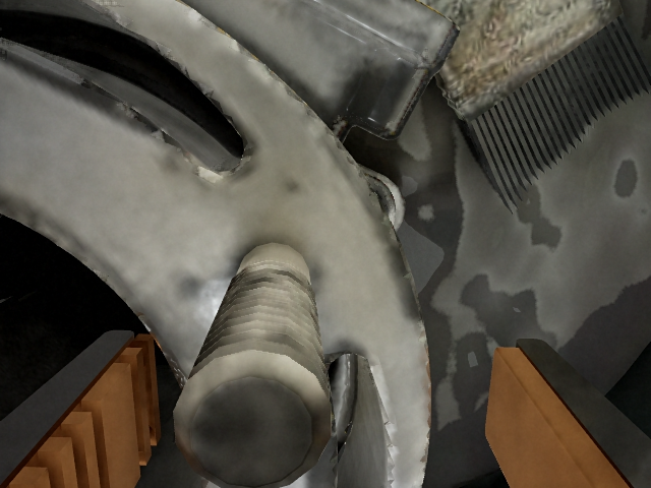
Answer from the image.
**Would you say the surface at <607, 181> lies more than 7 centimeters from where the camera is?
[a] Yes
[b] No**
[a] Yes

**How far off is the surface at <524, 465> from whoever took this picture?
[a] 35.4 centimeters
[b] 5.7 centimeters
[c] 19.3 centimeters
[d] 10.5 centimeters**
[b] 5.7 centimeters

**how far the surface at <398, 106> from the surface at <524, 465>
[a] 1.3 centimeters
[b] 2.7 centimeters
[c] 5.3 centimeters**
[c] 5.3 centimeters

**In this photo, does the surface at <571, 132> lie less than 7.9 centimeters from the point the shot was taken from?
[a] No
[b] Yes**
[a] No

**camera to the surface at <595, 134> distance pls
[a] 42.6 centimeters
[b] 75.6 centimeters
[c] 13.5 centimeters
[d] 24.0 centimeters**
[c] 13.5 centimeters

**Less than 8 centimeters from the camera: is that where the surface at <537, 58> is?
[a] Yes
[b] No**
[b] No

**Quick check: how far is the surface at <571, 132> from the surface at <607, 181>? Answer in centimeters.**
1.9 centimeters

